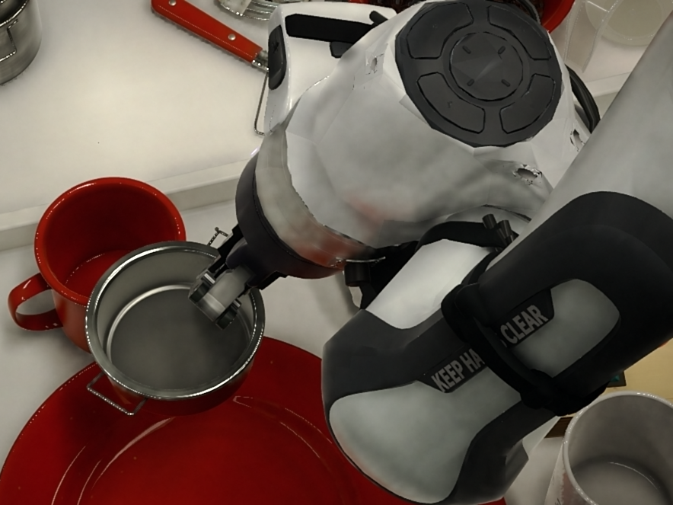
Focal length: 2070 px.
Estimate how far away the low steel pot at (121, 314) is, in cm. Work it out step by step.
Actual size ~ 9.9 cm
Edge pixels: (149, 245), (193, 414)
Size in the image = sqrt((193 - 149)**2 + (414 - 245)**2) = 175 px
Depth = focal length * actual size / size in the image = 2070 * 9.9 / 175 = 117.1 cm
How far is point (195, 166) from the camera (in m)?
1.375
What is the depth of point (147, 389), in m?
1.122
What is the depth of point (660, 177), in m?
0.706
